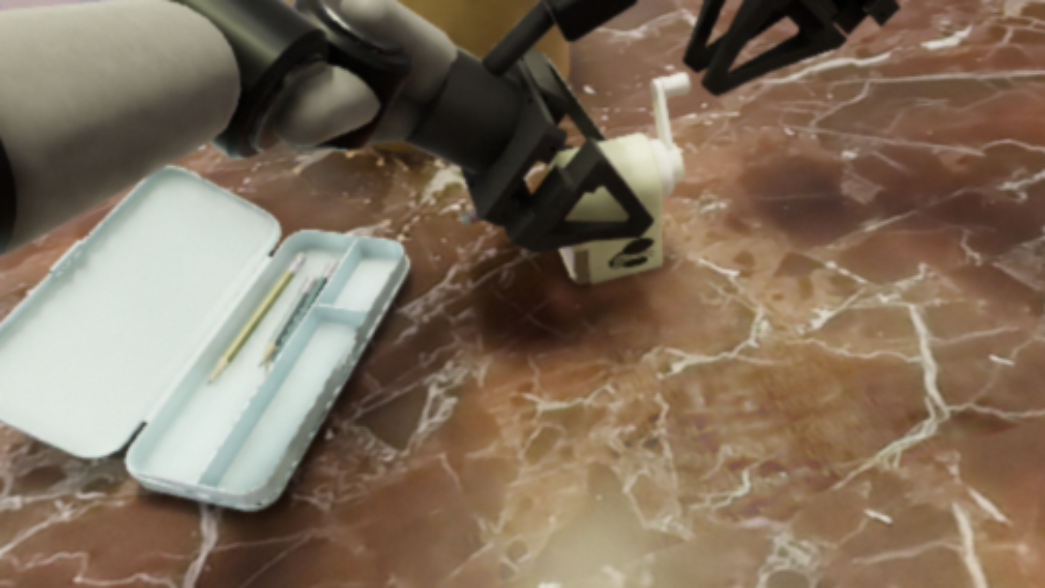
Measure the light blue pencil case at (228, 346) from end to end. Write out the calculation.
Actual span ≈ 18.7 cm
Opposite edges: (51, 267), (338, 395)
Span in the image = √((338 − 51)² + (395 − 267)²) = 314 px
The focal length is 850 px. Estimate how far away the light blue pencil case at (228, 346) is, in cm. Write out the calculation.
Depth = focal length × actual span ÷ span in the image = 850 × 18.7 ÷ 314 = 50.6 cm
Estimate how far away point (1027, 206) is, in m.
0.56
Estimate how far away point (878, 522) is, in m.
0.41
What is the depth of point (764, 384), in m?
0.47
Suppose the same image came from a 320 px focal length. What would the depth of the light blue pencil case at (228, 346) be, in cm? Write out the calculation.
Depth = focal length × actual span ÷ span in the image = 320 × 18.7 ÷ 314 = 19.1 cm
